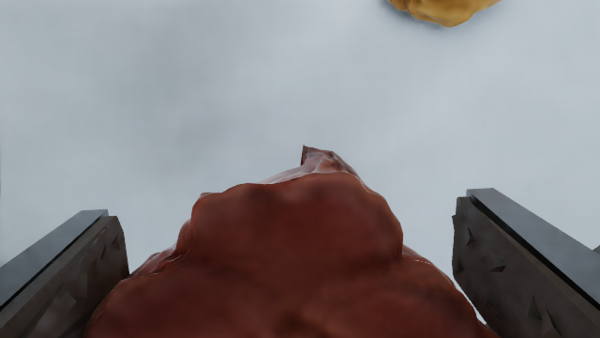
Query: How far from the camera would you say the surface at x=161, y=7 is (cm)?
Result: The distance between the lens and the surface at x=161, y=7 is 14.9 cm.
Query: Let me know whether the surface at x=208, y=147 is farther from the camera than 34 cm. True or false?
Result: false
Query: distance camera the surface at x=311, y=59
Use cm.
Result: The surface at x=311, y=59 lies at roughly 15.7 cm from the camera.
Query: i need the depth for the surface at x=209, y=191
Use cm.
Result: Seen from the camera, the surface at x=209, y=191 lies at a depth of 17.1 cm.
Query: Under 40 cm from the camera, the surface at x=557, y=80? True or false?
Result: true
